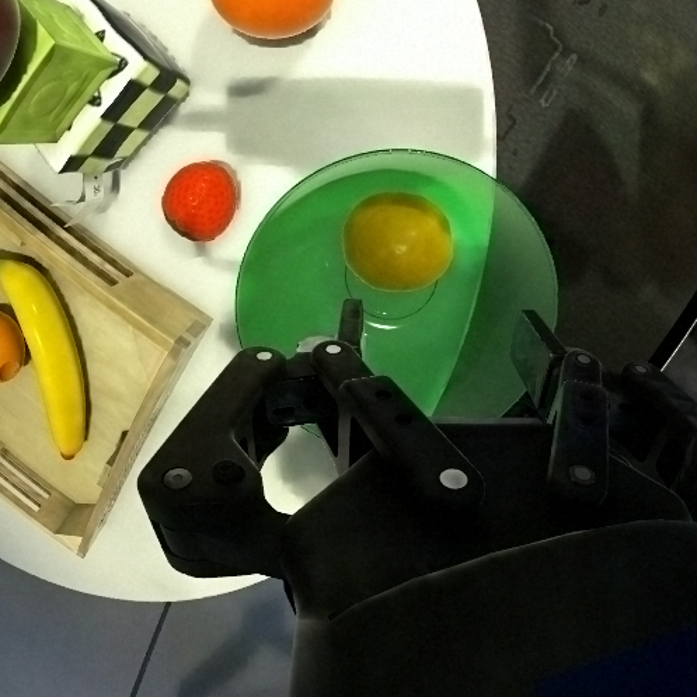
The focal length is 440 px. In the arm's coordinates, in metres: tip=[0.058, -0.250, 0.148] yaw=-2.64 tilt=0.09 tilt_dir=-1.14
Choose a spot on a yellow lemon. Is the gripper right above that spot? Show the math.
Yellow lemon: pixel (407, 251)
Where the gripper would land: (420, 281)
Offset right in the image: about -0.009 m
Offset up in the image: about 0.016 m
Image right, in the arm's axes = (cos(yaw), sin(yaw)) = (cos(-2.64), sin(-2.64)) = (-0.877, -0.481)
Image up, in the arm's axes = (-sin(yaw), cos(yaw)) = (0.481, -0.877)
Move = offset right * image right + offset up * image up = -0.009 * (-0.877, -0.481) + 0.016 * (0.481, -0.877) = (0.016, -0.010) m
Goal = tip + move = (0.058, -0.250) + (0.016, -0.010) = (0.074, -0.260) m
Distance to move = sqrt(0.016^2 + (-0.010)^2) = 0.019 m
Lined up (within 0.02 m)? 0.019 < 0.02, so yes
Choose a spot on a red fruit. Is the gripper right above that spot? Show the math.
Red fruit: pixel (206, 199)
Where the gripper would land: (420, 281)
Offset right in the image: about -0.117 m
Offset up in the image: about 0.038 m
Image right, in the arm's axes = (cos(yaw), sin(yaw)) = (cos(-2.64), sin(-2.64)) = (-0.877, -0.481)
Image up, in the arm's axes = (-sin(yaw), cos(yaw)) = (0.481, -0.877)
Move = offset right * image right + offset up * image up = -0.117 * (-0.877, -0.481) + 0.038 * (0.481, -0.877) = (0.121, 0.023) m
Goal = tip + move = (0.058, -0.250) + (0.121, 0.023) = (0.179, -0.227) m
Distance to move = sqrt(0.121^2 + 0.023^2) = 0.123 m
Lined up (within 0.02 m)? 0.123 >= 0.02, so no
